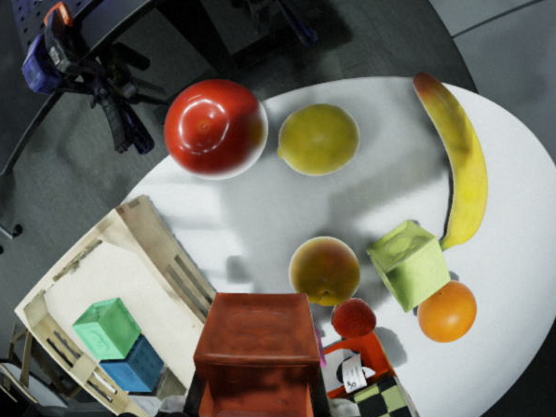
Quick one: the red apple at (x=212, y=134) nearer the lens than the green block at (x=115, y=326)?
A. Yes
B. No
A
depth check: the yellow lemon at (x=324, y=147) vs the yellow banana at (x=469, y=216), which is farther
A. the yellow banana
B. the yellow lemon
A
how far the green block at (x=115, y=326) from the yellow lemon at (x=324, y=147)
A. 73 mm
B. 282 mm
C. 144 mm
B
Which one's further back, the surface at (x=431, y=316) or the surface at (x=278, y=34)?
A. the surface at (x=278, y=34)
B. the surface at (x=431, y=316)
A
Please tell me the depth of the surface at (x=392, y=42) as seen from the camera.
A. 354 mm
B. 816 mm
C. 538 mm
B
